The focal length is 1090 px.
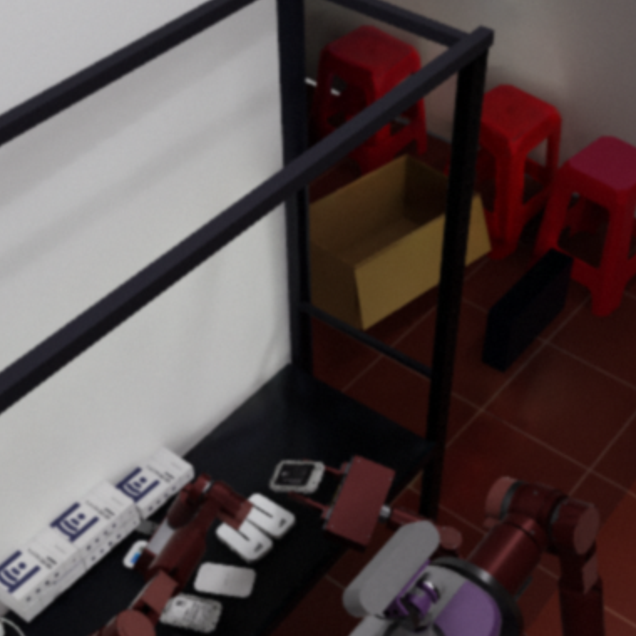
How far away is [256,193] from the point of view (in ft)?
4.567

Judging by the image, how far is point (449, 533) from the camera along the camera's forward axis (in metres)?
2.006

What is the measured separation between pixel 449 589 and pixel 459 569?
6.4 centimetres

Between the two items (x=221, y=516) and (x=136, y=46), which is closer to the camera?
(x=136, y=46)

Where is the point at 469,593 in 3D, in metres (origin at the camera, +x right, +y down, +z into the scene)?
(0.216, 0.393, 1.528)

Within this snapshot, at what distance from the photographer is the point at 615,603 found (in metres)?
2.941

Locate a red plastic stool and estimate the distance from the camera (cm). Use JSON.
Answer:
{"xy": [613, 178], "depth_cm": 357.4}

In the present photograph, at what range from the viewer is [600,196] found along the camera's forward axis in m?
3.567

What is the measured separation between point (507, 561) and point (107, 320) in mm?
757

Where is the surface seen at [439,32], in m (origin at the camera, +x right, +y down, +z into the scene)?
(0.188, -0.440, 1.700)

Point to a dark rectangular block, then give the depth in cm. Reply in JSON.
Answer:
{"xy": [536, 290], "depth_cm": 375.3}

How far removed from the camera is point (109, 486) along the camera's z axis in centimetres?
212.9

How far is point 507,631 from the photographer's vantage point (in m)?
1.602

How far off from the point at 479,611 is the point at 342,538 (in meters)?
0.499

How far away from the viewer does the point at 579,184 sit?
3606 mm

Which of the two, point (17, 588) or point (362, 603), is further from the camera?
point (17, 588)

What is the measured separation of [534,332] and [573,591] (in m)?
1.991

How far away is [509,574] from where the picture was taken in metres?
1.629

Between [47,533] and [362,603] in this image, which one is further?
[47,533]
